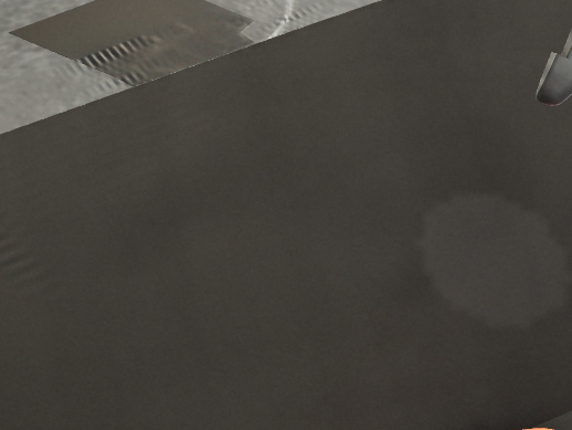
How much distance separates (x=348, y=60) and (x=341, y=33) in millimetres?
14

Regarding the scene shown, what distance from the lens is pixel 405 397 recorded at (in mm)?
384

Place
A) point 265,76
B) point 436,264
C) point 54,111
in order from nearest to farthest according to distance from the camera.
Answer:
point 436,264, point 265,76, point 54,111

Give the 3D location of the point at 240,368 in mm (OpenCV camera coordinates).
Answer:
(-10, 33, 397)

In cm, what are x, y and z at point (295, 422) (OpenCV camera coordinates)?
(0.2, 4.3, 38.2)

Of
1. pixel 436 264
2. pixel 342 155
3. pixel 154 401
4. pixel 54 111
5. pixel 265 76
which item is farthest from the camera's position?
pixel 54 111

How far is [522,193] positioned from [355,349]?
65 mm

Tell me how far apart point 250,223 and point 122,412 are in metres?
0.067

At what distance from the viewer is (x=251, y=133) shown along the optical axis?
466mm

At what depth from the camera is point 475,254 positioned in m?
0.419

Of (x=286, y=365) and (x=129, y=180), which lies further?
(x=129, y=180)

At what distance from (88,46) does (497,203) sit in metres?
1.487

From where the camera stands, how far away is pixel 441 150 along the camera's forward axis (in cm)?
45.2

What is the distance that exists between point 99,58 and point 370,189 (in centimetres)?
145.0

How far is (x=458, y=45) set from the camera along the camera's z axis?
488 mm

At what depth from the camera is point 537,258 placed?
416 millimetres

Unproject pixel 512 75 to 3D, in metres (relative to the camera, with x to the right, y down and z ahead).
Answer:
(0.059, -0.036, 0.474)

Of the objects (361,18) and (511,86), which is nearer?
(511,86)

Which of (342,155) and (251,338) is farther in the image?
(342,155)

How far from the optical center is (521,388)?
383mm

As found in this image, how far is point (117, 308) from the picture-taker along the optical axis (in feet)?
1.369

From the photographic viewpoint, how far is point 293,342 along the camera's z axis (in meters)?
0.402
